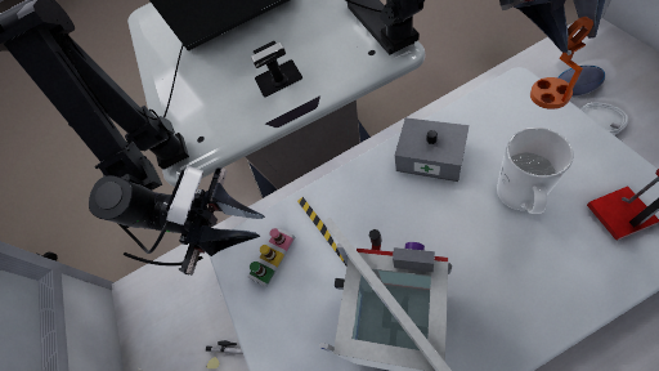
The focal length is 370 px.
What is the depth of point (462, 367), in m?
0.520
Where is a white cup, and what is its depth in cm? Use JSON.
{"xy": [530, 179], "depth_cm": 51.3}
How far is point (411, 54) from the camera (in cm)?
88.1
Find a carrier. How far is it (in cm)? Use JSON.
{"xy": [551, 88], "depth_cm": 54.5}
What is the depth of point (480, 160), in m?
0.667
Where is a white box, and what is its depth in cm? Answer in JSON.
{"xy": [394, 329], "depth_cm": 40.2}
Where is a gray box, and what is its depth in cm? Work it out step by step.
Position in the image: (442, 146)
Edges: (397, 142), (464, 153)
Apparent span = sqrt((464 - 397)**2 + (153 - 142)**2) = 68 px
Actual span ~ 11.3 cm
Distance = focal length * actual span / apparent span = 370 * 11.3 / 68 = 61.5 cm
